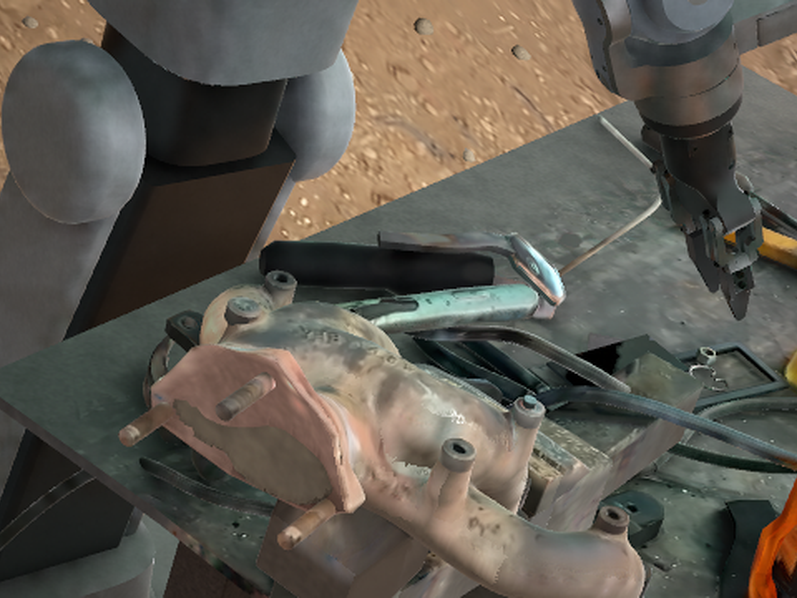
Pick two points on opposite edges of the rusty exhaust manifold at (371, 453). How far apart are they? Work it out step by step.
Actual size ≈ 27.1 cm
Endpoints: (182, 358), (645, 592)
Size in pixels = √((645 − 182)² + (592 − 358)²) = 519 px
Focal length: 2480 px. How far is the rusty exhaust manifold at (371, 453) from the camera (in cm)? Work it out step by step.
Distance from the camera = focal length × actual size / size in pixels = 2480 × 27.1 / 519 = 129.5 cm
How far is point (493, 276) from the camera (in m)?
1.952
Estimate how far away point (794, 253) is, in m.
2.158
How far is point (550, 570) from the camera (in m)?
1.266
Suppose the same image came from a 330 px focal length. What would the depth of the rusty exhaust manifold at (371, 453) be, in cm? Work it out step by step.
Distance from the camera = focal length × actual size / size in pixels = 330 × 27.1 / 519 = 17.2 cm
